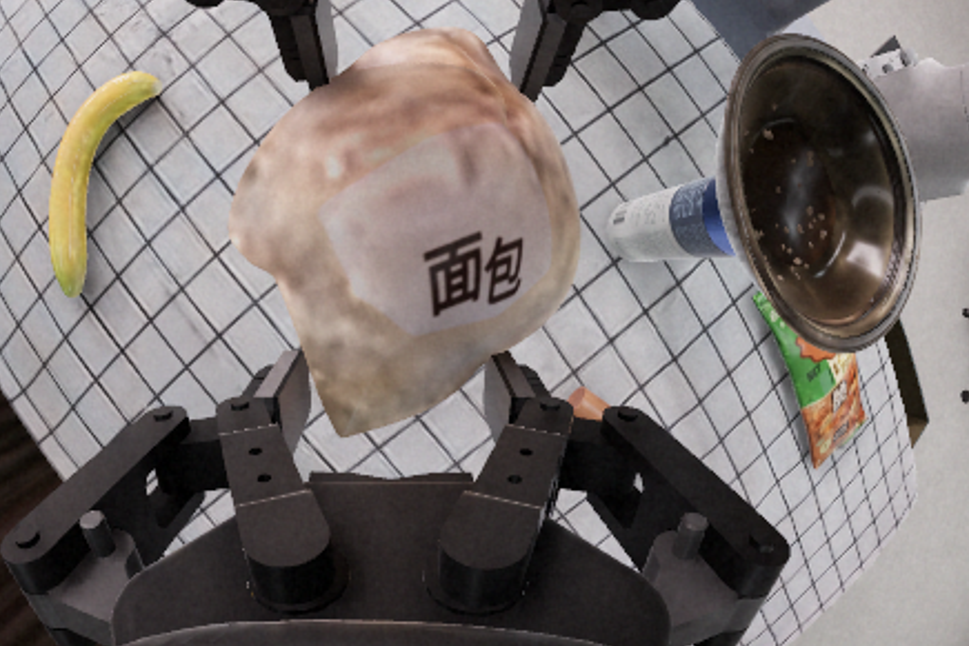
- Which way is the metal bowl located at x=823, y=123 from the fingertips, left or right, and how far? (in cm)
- Right by 19.6 cm
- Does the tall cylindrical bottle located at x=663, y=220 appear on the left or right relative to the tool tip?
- Right
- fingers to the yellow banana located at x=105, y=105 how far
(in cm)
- 33.7 cm
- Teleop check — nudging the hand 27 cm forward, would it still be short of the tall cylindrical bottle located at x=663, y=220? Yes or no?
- No
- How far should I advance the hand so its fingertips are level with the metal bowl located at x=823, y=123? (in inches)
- 1.5 in
